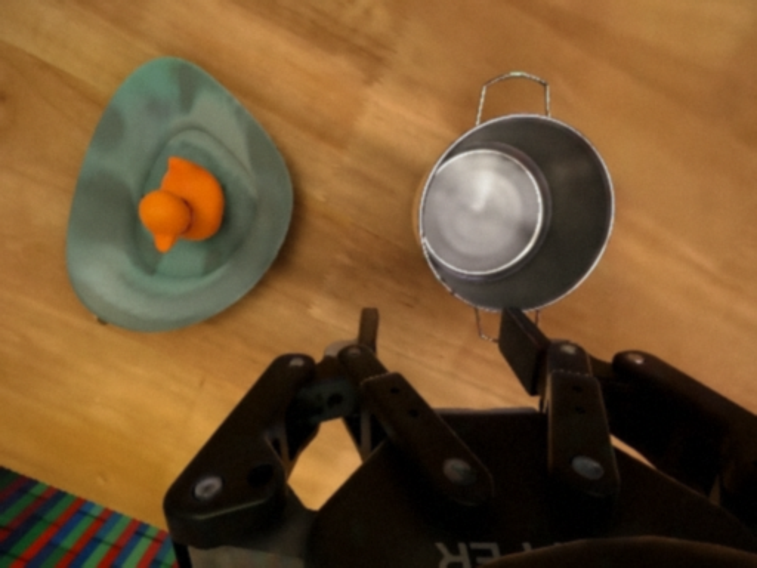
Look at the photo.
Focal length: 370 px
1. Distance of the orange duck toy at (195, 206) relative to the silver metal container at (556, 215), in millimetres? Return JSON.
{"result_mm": 220}
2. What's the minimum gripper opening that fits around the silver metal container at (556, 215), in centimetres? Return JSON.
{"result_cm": 9.5}
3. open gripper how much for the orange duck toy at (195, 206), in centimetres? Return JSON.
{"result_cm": 4.3}
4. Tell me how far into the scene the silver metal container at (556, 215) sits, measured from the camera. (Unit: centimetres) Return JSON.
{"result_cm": 23.1}
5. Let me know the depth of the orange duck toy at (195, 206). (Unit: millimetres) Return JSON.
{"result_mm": 218}
